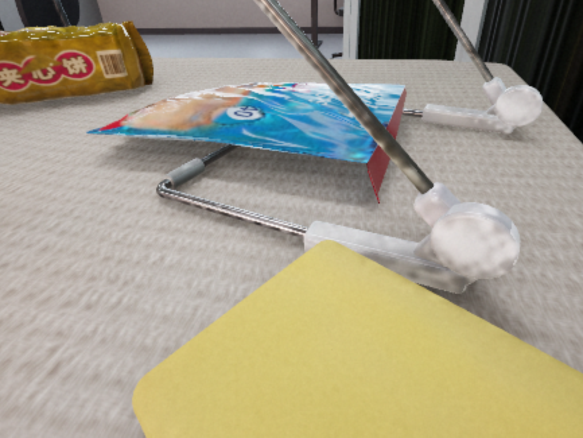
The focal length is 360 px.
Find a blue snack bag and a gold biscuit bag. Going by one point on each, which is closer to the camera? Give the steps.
Blue snack bag: at (296, 117), depth ≈ 20.5 cm
Gold biscuit bag: at (70, 51), depth ≈ 31.9 cm
Depths: 20.5 < 31.9
Closer to the camera: blue snack bag
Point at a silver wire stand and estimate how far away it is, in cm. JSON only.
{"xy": [490, 241], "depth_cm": 11.0}
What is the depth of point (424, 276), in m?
0.13
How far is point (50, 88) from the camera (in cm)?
33.4
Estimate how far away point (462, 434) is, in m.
0.07
